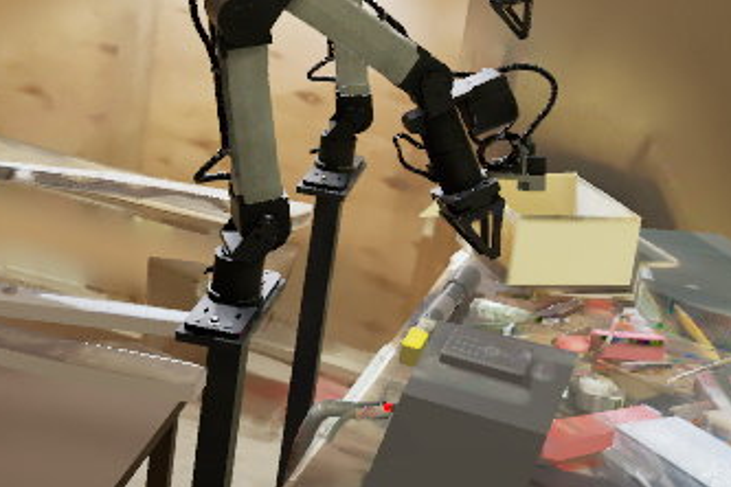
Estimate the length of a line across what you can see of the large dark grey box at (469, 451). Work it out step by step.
Real size ≈ 13.7 cm
Endpoints: (388, 426), (533, 472)
Size in the image = √((533 - 388)² + (472 - 426)²) = 152 px
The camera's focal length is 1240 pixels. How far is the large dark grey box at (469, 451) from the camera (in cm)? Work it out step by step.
Depth = focal length · real size / size in the image = 1240 · 13.7 / 152 = 111.8 cm
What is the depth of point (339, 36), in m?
1.472
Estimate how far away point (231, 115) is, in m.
1.460
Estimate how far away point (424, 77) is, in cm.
150.8
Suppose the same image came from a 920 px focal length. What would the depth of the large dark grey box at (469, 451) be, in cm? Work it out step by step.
Depth = focal length · real size / size in the image = 920 · 13.7 / 152 = 82.9 cm
